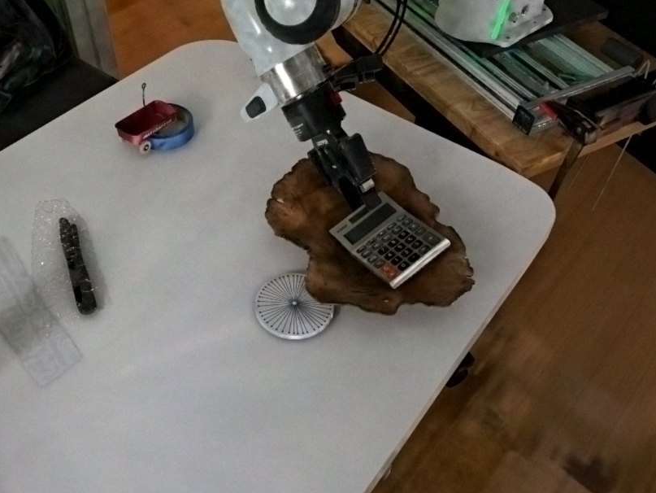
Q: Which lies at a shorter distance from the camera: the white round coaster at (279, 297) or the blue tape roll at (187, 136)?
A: white round coaster
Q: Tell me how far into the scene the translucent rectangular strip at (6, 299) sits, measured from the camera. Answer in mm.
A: 883
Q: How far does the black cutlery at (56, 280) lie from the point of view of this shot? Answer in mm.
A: 889
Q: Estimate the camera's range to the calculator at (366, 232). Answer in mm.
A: 960
